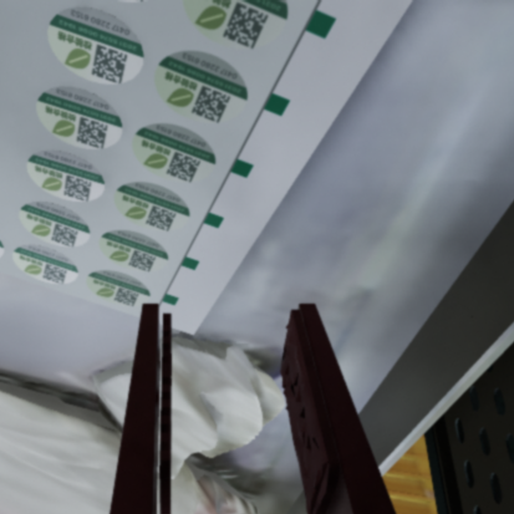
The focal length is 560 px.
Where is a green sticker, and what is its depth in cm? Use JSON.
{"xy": [77, 127], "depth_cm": 15.0}
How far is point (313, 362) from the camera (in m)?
0.119
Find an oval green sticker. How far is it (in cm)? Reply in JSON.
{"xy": [91, 54], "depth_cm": 13.4}
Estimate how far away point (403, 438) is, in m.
0.211
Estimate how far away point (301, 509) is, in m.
0.339
